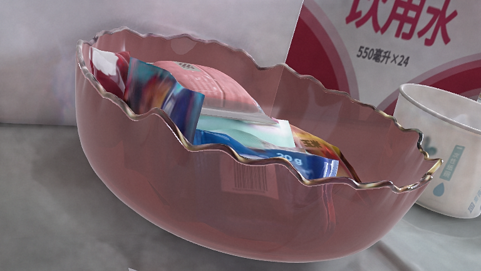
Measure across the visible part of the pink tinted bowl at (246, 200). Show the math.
Real span ~ 18.0 cm
Opposite edges: (75, 97), (407, 210)
Span in pixels = sqrt((407 - 75)**2 + (210 - 97)**2) = 351 px
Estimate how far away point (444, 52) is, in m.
0.653
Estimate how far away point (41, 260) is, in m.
0.262
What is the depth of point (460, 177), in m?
0.444
